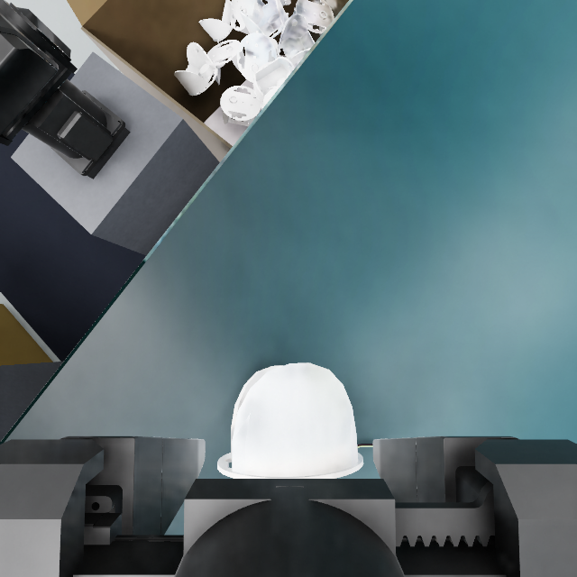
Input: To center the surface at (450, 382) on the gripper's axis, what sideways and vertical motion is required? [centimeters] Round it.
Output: right: 11 cm; up: 2 cm
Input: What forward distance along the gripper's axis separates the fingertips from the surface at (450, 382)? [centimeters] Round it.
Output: about 7 cm
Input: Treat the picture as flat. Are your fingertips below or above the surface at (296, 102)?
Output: below
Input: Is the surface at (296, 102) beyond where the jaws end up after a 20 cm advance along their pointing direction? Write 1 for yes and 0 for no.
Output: 0
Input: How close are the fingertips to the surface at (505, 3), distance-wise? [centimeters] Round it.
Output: about 37 cm
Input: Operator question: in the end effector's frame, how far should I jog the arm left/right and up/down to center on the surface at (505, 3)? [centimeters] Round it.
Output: right: 17 cm; up: 31 cm
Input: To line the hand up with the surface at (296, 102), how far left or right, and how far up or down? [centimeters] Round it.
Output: right: 1 cm; up: 25 cm
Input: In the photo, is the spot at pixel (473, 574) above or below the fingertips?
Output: below
